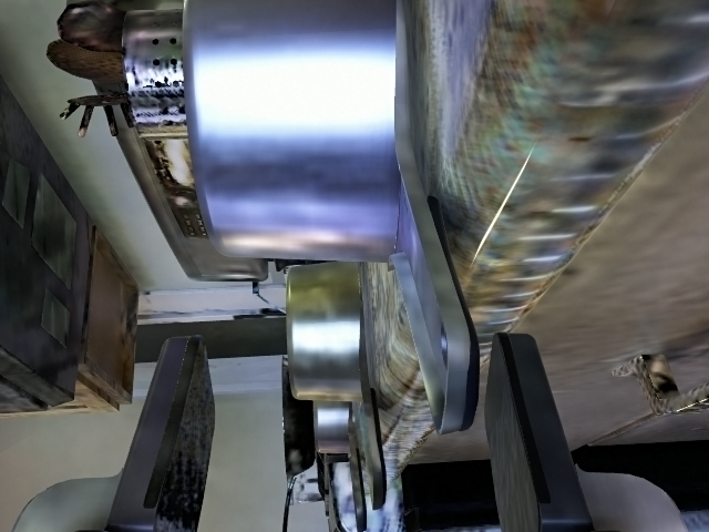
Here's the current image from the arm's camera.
Q: Estimate depth: the wooden pasta fork at x=111, y=101. Reply in plain English.
A: The camera is 74.1 cm from the wooden pasta fork at x=111, y=101.
Q: What's the range from the camera to the small silver measuring cup at x=326, y=412? Reply in plain English.
A: Estimated at 46.8 cm.
Q: For this image, determine the depth of pixel x=465, y=458. Reply in plain English.
A: Pixel x=465, y=458 sits about 53.7 cm away.
Q: Tell me the distance between the camera and pixel x=134, y=276. Reply in plain English.
A: Roughly 179.8 cm.
Q: How far does pixel x=685, y=249 lie from the point of view of this shot? Reply in plain English.
A: About 18.2 cm from the camera.
